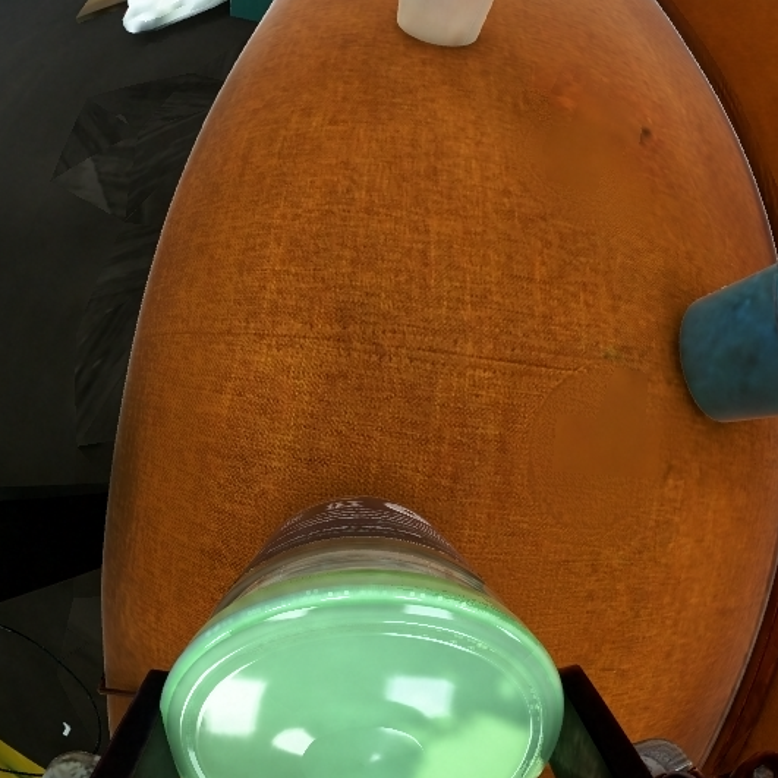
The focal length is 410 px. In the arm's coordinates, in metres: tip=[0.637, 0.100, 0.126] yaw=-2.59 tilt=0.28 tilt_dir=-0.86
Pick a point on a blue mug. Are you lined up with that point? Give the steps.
Blue mug: pixel (769, 365)
Going straight down, the gripper lands at: (367, 588)
Error right in the image ≈ 0.200 m
Error up in the image ≈ 0.089 m
Image right, in the arm's axes = (cos(yaw), sin(yaw)) = (cos(-2.59), sin(-2.59)) = (-0.852, -0.524)
Image up, in the arm's axes = (-sin(yaw), cos(yaw)) = (0.524, -0.852)
Move = error right × image right + error up × image up = 0.200 × (-0.852, -0.524) + 0.089 × (0.524, -0.852) = (-0.124, -0.181) m
New position = tip + move = (0.637, 0.100) + (-0.124, -0.181) = (0.513, -0.081) m
Length of the move = √((-0.124)² + (-0.181)²) = 0.219 m
Lined up (within 0.02 m)? 0.219 ≥ 0.02, so no
